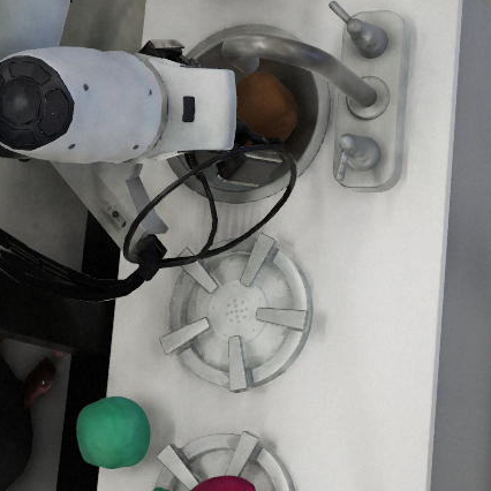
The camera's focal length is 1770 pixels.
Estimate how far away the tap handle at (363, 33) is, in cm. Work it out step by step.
Physical size ≈ 6.4 cm
Endpoints: (330, 1), (382, 52)
Apparent size = √((382 − 330)² + (52 − 1)²) = 73 px
Depth = focal length × physical size ÷ apparent size = 1770 × 6.4 ÷ 73 = 155.2 cm
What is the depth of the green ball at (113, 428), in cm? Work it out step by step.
Physical size ≈ 6.3 cm
Endpoints: (113, 395), (113, 469)
Apparent size = 469 − 395 = 74 px
Depth = focal length × physical size ÷ apparent size = 1770 × 6.3 ÷ 74 = 150.7 cm
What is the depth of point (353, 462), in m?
1.475
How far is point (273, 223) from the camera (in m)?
1.546
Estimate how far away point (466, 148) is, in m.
1.577
